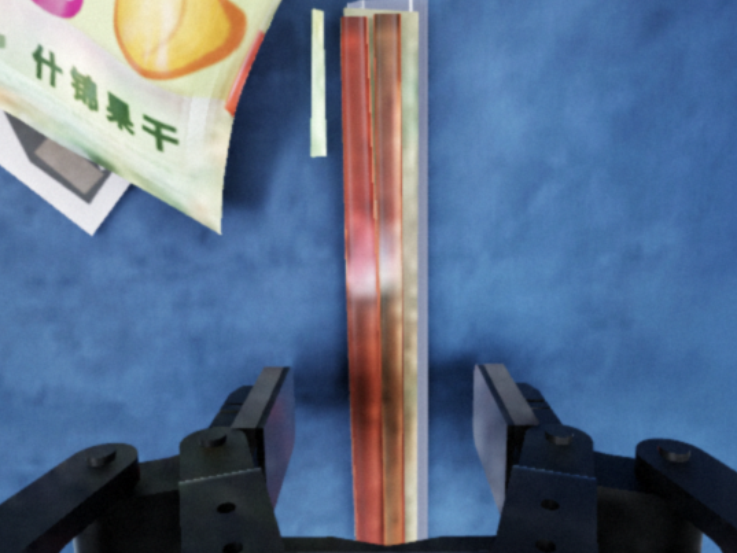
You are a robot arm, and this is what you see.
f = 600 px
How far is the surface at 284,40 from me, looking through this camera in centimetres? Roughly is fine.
15
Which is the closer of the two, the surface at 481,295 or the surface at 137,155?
surface at 137,155
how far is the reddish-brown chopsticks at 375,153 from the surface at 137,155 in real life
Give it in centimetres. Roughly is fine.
6
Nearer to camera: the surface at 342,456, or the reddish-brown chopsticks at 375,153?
reddish-brown chopsticks at 375,153
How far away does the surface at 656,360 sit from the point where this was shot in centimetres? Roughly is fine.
17
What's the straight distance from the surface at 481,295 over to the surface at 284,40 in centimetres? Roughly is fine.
8
